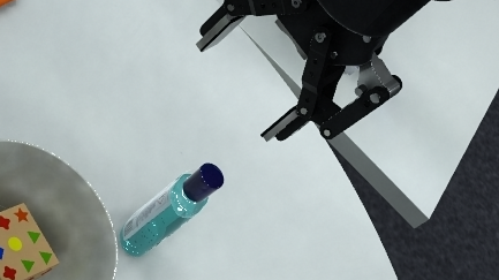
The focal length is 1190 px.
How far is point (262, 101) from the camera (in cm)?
119.6
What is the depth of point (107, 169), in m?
1.039
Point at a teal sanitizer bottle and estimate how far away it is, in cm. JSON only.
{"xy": [172, 197], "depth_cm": 95.4}
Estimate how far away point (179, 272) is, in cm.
103.8
